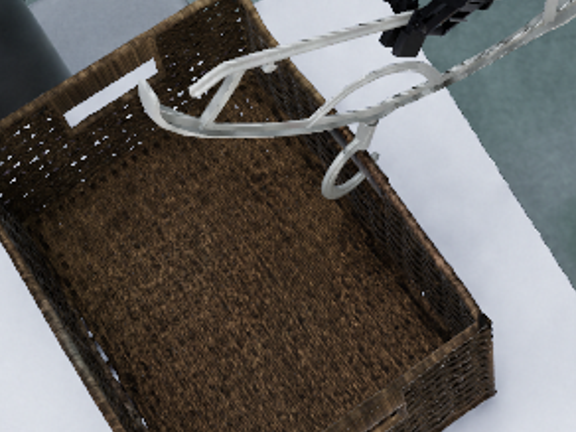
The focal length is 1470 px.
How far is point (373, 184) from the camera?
3.574 ft

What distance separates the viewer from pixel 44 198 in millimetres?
1226

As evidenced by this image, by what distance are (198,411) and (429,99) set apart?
0.32 meters

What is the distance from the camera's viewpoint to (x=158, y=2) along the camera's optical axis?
1.80 meters

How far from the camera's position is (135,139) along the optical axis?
123.4 centimetres

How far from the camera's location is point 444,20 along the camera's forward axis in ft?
3.13

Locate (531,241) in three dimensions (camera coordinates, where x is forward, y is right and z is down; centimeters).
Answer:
(115.3, 19.2, 2.0)

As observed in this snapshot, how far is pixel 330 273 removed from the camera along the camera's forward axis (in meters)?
1.17

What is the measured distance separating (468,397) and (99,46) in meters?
0.86

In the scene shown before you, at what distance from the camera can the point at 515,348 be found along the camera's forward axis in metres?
1.12

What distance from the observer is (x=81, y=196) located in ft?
4.07

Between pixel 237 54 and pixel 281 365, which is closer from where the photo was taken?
pixel 281 365

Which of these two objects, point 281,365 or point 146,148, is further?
point 146,148

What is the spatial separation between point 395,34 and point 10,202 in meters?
0.38

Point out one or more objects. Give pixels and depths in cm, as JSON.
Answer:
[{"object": "light grey plastic clothes hanger", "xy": [575, 0], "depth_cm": 109.5}]

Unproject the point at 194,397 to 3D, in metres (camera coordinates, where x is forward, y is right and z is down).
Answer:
(1.144, -0.073, 0.141)

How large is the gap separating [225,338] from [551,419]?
10.28 inches
